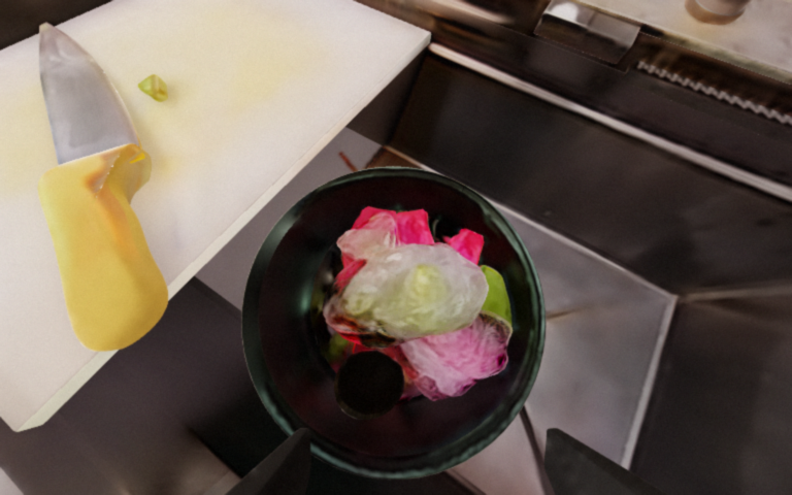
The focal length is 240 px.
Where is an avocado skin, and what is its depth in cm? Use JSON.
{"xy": [378, 380], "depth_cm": 23.5}
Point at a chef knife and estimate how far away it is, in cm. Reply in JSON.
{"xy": [129, 303], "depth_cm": 10.3}
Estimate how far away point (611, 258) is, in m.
0.327
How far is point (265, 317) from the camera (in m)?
0.188
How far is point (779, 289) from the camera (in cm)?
23.4
